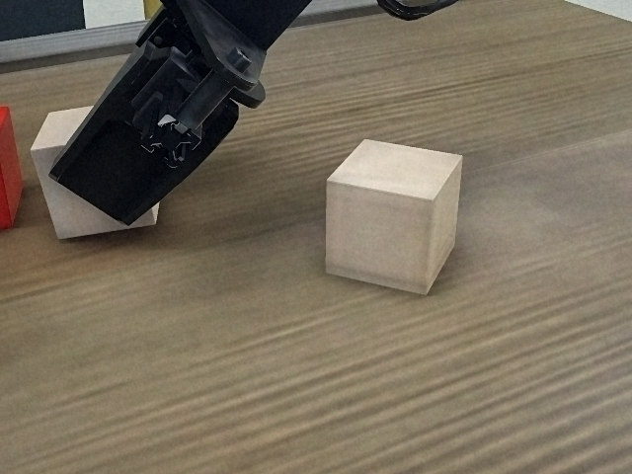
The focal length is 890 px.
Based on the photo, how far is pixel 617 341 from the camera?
0.704 ft

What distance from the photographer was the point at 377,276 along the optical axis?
234mm

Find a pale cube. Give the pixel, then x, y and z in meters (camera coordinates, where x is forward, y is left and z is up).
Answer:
[396,235], at (0.226, -0.021, 0.000)

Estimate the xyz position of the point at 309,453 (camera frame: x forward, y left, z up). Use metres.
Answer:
(0.181, 0.001, -0.044)

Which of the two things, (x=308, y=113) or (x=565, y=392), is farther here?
(x=308, y=113)

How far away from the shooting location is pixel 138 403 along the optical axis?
194 mm

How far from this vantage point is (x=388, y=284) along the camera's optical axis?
0.767 feet

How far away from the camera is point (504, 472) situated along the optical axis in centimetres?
17.6

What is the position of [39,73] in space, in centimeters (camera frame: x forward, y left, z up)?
(38.0, 11.8, 7.0)

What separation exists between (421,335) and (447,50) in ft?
0.735

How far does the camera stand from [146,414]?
0.191 metres

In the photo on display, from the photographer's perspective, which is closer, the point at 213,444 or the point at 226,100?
the point at 213,444

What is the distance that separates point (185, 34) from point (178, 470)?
13.4cm

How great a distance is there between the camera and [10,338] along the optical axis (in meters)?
0.215

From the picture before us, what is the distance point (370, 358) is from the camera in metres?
0.208

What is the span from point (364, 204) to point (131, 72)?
0.067 metres

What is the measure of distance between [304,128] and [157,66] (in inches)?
4.50

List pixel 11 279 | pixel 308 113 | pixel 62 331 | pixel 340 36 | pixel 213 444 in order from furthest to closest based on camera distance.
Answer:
pixel 340 36 → pixel 308 113 → pixel 11 279 → pixel 62 331 → pixel 213 444
